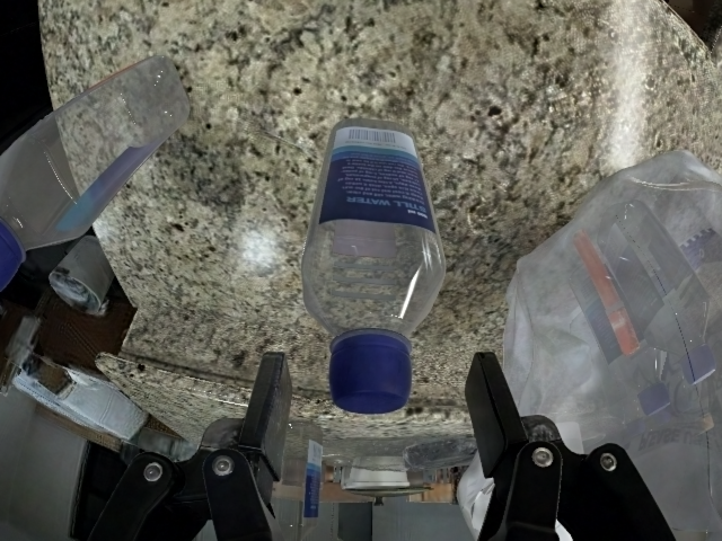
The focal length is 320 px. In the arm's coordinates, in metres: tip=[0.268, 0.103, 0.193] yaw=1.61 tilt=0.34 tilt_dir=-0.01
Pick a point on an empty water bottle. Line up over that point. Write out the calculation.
Empty water bottle: pixel (359, 263)
Where the gripper would land: (374, 147)
Offset right in the image ≈ -0.007 m
Offset up in the image ≈ 0.018 m, after correcting for the viewing angle (in raw pixels, the point is below the landing spot)
Image right, in the arm's axes = (cos(yaw), sin(yaw)) = (cos(1.61), sin(1.61)) = (-0.039, 0.999)
Image up, in the arm's axes = (-sin(yaw), cos(yaw)) = (-0.999, -0.039)
Move = offset right × image right + offset up × image up = -0.007 × (-0.039, 0.999) + 0.018 × (-0.999, -0.039) = (-0.018, -0.008) m
New position = tip + move = (0.268, 0.103) + (-0.018, -0.008) = (0.250, 0.095) m
Distance to move = √((-0.018)² + (-0.008)²) = 0.01970 m
Lined up already (within 0.02 m)? 0.01970 < 0.02, so yes
